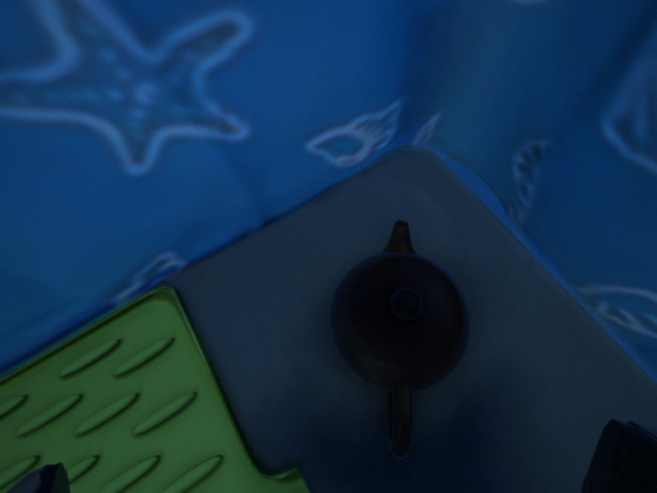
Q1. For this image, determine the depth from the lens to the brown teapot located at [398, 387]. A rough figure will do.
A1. around 0.15 meters

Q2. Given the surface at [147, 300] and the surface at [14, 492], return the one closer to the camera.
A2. the surface at [14, 492]

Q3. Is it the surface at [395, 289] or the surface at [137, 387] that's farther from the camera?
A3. the surface at [137, 387]

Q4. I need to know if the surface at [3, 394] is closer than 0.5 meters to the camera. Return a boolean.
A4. true

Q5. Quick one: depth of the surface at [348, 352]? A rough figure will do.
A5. around 0.16 meters

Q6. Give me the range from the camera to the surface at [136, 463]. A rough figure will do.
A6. around 0.19 meters

